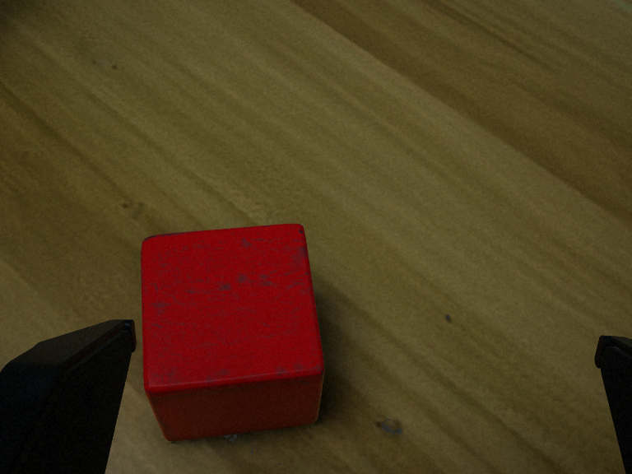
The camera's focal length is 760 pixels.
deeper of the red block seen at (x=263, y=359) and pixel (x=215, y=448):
pixel (x=215, y=448)
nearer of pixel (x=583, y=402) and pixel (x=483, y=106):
pixel (x=583, y=402)
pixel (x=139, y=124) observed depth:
10 inches
